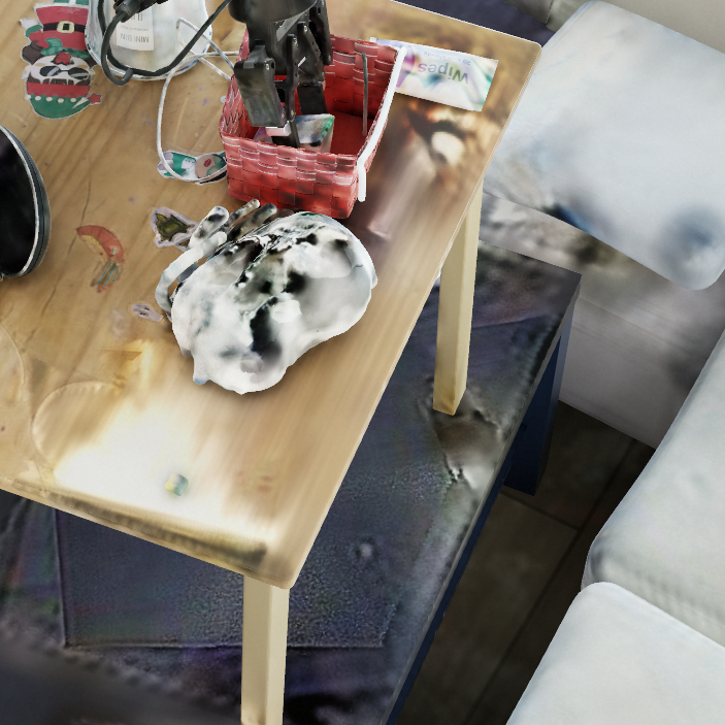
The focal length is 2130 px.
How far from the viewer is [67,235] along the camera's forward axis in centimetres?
178.1

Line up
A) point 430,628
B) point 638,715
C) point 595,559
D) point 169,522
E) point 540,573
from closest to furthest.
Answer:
1. point 169,522
2. point 638,715
3. point 595,559
4. point 430,628
5. point 540,573

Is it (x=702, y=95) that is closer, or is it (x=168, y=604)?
(x=168, y=604)

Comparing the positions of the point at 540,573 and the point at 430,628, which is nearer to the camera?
the point at 430,628

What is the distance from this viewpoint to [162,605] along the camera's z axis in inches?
85.83

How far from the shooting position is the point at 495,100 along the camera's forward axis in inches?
74.23

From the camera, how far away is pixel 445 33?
1.932 meters

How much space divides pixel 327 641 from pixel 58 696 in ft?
0.902

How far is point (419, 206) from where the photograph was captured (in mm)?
1811

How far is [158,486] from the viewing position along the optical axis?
5.376 feet

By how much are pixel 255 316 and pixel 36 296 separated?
0.674ft

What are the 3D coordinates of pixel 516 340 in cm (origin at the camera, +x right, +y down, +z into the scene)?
(17.3, -2.4, 239.3)

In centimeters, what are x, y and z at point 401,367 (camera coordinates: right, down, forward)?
(4.4, 0.6, 236.7)

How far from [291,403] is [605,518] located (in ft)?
3.669

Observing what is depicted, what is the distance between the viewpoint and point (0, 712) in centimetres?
210.4

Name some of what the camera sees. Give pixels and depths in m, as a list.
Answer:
- white cable [228,54]: 1.868 m
- crumpled bag [239,342]: 1.654 m

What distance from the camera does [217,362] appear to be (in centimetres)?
166.5

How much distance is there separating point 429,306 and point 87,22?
649 mm
